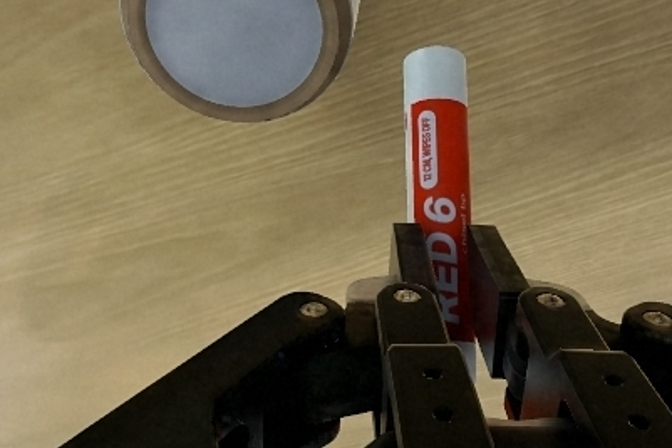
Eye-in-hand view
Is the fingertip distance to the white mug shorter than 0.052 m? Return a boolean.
false

